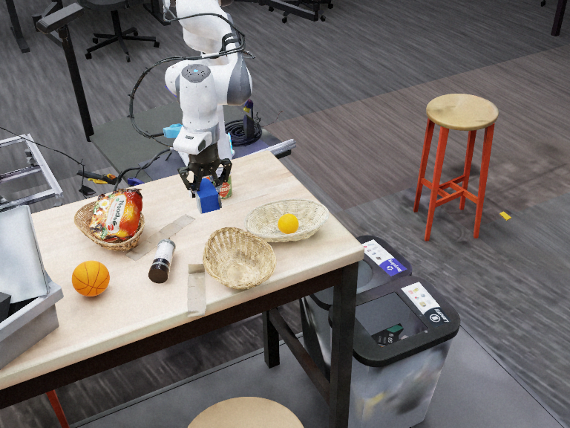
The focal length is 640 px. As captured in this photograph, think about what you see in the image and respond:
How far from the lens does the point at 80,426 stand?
8.045 ft

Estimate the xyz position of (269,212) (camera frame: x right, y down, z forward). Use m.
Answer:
(-0.043, -0.005, 1.784)

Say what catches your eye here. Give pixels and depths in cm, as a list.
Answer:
- stool (456,114): 298.9 cm
- noodle packet (125,222): 169.8 cm
- cardboard strip (151,245): 172.5 cm

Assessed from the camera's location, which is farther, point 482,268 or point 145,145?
point 482,268

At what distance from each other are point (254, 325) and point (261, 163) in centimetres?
103.5

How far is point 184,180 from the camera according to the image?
5.253 feet

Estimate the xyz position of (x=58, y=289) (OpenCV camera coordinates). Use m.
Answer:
(-0.503, 0.167, 1.415)

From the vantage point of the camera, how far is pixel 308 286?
1700 millimetres

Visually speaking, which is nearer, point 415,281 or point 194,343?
point 415,281

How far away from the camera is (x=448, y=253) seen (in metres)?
3.23

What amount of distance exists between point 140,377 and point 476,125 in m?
1.84

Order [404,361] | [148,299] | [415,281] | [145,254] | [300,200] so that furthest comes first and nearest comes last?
1. [415,281]
2. [404,361]
3. [300,200]
4. [145,254]
5. [148,299]

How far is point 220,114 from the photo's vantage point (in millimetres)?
2136

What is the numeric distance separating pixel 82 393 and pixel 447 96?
84.46 inches

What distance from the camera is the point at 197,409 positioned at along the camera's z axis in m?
2.50

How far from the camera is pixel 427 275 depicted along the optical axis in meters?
3.10

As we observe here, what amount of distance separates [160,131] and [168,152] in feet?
0.57

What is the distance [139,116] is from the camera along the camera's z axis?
2.58 metres
